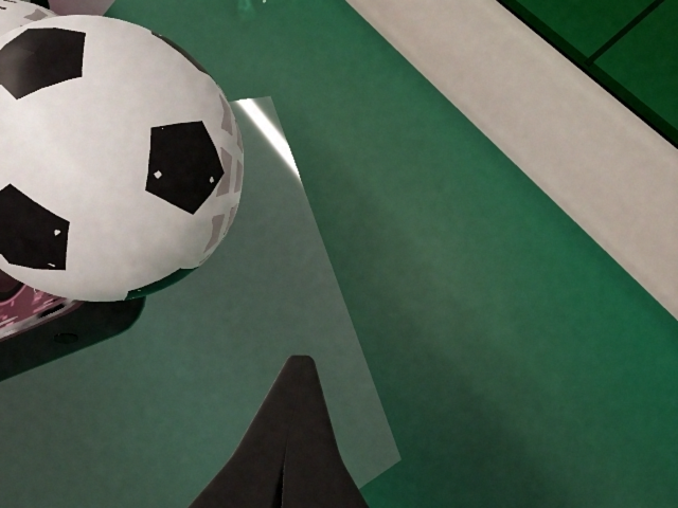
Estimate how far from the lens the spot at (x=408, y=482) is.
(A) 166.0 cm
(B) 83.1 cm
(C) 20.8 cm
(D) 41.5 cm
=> (C)
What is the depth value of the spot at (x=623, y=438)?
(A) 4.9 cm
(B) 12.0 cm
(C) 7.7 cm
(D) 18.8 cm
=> (D)
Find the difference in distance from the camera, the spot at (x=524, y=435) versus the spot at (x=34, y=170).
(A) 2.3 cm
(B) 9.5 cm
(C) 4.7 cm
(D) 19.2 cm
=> (B)
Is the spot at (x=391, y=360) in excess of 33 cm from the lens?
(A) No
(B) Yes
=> (A)
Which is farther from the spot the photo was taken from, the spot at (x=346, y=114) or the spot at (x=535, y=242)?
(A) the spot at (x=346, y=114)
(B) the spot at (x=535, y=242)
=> (A)
